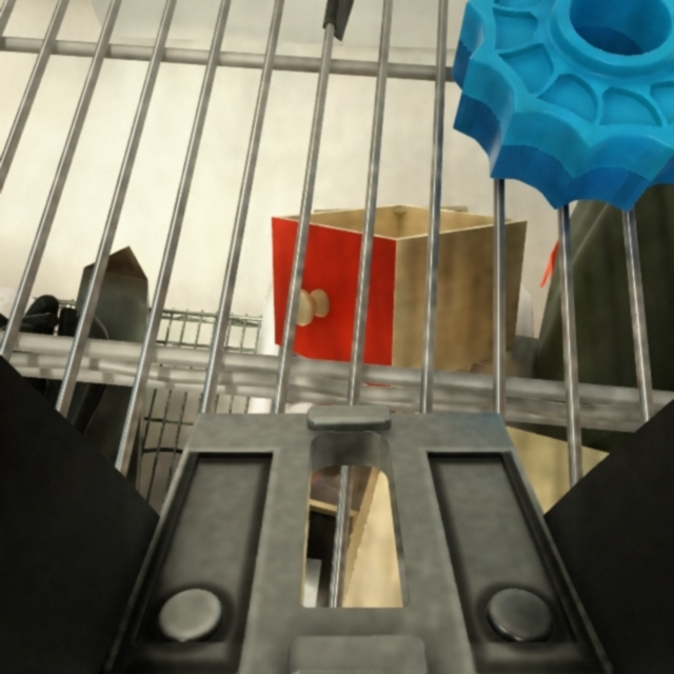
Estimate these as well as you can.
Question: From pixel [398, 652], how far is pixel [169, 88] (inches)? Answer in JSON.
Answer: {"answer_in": 47.5}

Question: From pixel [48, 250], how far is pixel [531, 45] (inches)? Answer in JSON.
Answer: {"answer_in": 38.2}

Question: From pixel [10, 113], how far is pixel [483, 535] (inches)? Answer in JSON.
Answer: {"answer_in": 49.8}

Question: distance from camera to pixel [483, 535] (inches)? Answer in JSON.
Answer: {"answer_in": 2.4}

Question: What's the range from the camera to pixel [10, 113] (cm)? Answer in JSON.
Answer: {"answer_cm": 109.3}

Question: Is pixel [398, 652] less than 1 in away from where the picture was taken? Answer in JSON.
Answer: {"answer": false}

